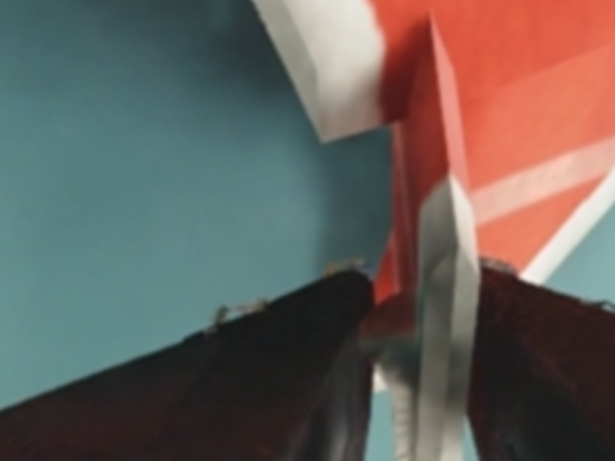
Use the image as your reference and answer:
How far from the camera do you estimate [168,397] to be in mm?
107

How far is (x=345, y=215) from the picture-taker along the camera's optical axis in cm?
19.1

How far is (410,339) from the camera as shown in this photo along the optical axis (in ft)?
0.43

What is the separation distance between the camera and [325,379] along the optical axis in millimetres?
115

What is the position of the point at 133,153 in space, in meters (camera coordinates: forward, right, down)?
(0.170, -0.019, -0.009)

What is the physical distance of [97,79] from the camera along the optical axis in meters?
0.16

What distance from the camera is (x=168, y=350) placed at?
0.407 feet

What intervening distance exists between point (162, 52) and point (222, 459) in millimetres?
80

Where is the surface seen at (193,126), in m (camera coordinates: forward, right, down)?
(0.172, -0.013, -0.012)

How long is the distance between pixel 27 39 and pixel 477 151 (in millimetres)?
49

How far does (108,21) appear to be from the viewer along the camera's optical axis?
6.24 inches

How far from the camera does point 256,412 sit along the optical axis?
0.10 metres

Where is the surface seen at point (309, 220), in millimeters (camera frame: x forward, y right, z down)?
(188, 0, -1)

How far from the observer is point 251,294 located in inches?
7.54

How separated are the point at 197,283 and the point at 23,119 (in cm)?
3.5
